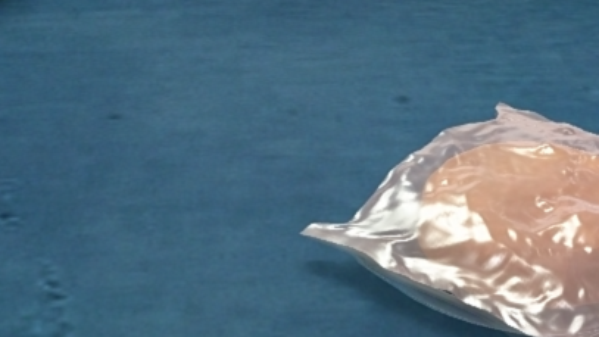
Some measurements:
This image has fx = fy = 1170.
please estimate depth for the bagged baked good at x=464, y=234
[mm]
341
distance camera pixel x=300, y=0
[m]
0.586
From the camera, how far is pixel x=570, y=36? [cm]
54.5
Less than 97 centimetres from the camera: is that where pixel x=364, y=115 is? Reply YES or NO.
YES
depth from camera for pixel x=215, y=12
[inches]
22.5
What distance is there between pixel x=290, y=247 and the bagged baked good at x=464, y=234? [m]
0.066
